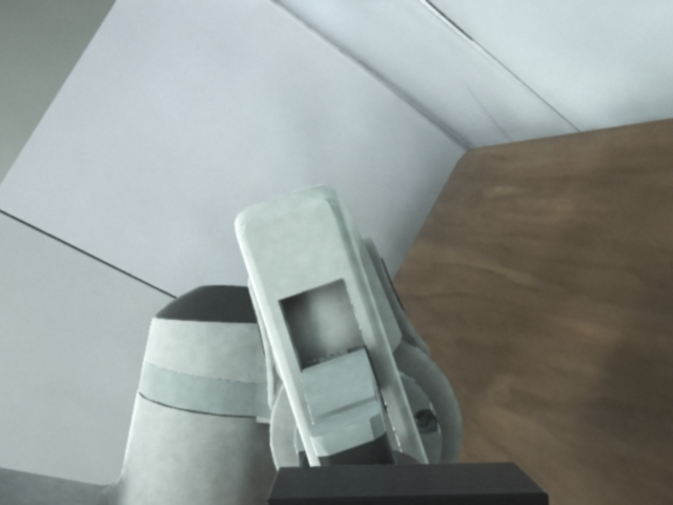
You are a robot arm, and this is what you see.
the spot at (153, 187) depth from viewpoint: 64.1 cm
the spot at (594, 356) distance from the spot at (11, 187): 60.5 cm
the spot at (455, 243) depth from viewpoint: 63.7 cm
